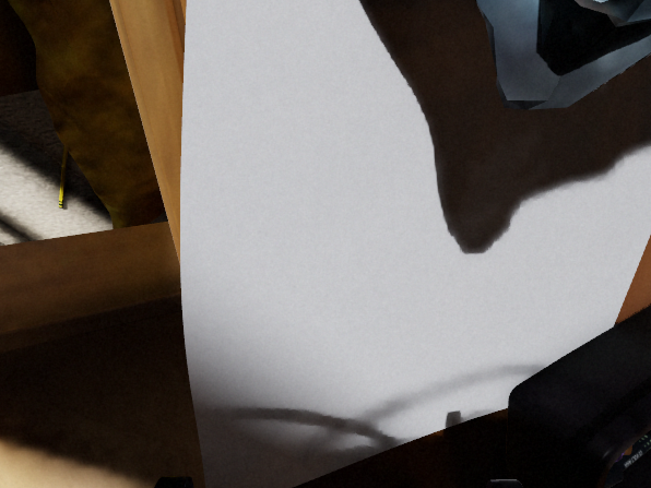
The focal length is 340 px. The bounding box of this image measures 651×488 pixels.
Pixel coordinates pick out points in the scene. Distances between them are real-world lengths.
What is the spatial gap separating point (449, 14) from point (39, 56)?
33.1 centimetres

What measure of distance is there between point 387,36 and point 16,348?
0.544 ft

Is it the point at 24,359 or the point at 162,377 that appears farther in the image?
the point at 162,377

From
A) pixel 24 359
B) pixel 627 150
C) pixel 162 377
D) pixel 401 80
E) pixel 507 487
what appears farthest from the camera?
pixel 162 377

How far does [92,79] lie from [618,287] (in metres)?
0.391

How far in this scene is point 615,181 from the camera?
0.462 ft

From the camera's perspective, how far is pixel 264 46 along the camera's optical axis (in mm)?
79

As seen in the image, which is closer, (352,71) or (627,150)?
(352,71)

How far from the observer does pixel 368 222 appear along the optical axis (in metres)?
0.102

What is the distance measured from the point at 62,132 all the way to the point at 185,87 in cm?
33.0

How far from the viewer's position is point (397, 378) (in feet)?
0.416

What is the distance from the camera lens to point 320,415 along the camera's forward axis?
11.8cm

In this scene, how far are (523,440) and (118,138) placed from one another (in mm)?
361

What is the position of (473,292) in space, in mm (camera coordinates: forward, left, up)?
(129, -58, -19)

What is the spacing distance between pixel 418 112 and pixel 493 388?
0.131 metres

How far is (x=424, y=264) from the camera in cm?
11.5

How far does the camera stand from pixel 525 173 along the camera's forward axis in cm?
12.0

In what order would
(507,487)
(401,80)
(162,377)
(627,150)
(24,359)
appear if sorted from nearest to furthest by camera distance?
(507,487) < (401,80) < (627,150) < (24,359) < (162,377)

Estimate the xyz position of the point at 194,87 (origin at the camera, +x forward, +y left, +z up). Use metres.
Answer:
(0.077, 0.028, 0.033)

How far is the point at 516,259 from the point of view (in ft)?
0.434

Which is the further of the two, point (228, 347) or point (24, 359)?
point (24, 359)

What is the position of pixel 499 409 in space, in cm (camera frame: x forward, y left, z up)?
(16.1, -8.8, -8.4)

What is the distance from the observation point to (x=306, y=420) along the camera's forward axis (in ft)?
0.380
